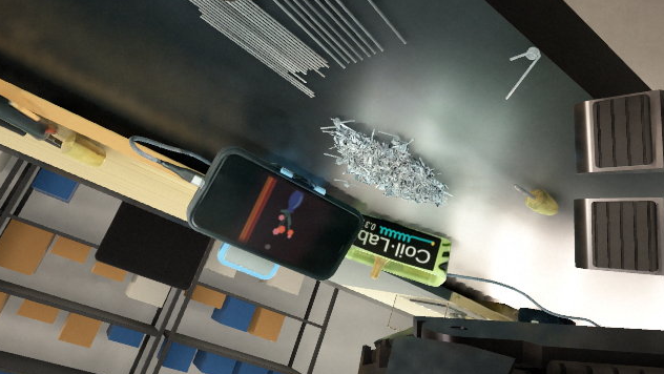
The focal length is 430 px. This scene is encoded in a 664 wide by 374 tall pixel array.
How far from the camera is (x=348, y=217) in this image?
0.402m

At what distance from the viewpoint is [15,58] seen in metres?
0.355

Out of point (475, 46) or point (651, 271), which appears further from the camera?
point (475, 46)

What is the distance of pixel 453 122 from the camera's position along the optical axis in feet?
0.746

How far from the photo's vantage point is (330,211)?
1.291ft

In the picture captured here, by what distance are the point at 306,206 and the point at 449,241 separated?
0.484ft

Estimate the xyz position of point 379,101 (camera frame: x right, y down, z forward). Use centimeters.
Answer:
(2.6, -4.6, 23.2)

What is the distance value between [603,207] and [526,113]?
7.8 centimetres

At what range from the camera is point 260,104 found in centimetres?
28.4

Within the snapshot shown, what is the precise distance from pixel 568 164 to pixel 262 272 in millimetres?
271

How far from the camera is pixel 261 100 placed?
0.912ft

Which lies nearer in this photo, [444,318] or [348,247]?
[444,318]

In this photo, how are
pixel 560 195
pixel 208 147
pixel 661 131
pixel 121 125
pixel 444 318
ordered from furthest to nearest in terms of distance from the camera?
pixel 121 125
pixel 208 147
pixel 560 195
pixel 661 131
pixel 444 318

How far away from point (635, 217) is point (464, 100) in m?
0.096

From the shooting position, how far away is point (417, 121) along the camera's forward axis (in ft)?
0.782

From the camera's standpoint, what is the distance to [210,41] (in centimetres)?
23.2

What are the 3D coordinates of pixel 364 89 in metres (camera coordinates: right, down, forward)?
(0.017, -0.051, 0.227)

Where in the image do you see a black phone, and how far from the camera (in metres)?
(328, 227), 0.397 metres
